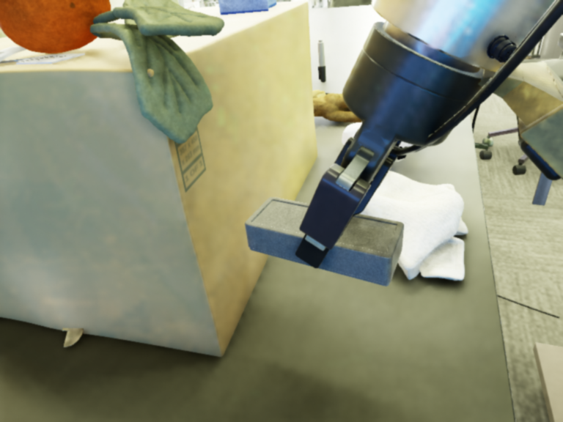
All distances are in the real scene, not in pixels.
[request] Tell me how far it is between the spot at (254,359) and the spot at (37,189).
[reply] 9.3 inches.
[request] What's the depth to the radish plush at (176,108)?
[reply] 10.1 inches.
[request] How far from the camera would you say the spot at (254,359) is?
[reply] 14.5 inches.
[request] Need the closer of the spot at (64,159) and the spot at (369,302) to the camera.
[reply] The spot at (64,159).
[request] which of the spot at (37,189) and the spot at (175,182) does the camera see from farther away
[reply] The spot at (37,189).
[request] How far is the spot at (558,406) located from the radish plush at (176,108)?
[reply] 42.9 inches.
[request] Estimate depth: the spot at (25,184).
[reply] 12.7 inches.
